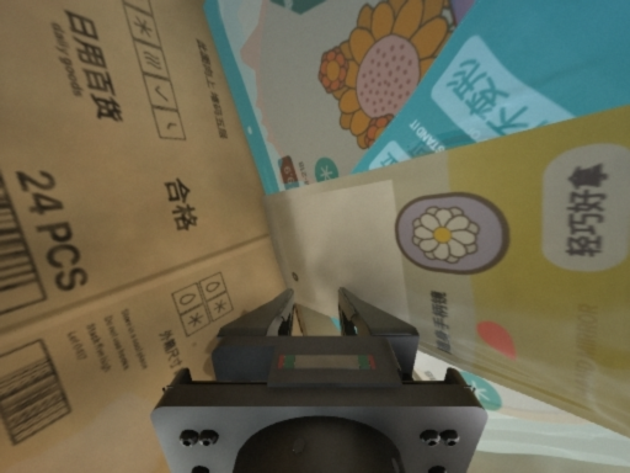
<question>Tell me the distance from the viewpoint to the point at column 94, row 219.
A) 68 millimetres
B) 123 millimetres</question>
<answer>B)</answer>
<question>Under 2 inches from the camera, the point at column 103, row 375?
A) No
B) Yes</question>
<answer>A)</answer>
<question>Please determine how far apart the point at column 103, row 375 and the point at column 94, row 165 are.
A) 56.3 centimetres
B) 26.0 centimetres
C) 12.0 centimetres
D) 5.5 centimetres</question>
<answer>C)</answer>
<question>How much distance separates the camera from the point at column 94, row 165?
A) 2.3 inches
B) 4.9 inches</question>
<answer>B)</answer>
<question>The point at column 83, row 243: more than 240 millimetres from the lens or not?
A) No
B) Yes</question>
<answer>A)</answer>
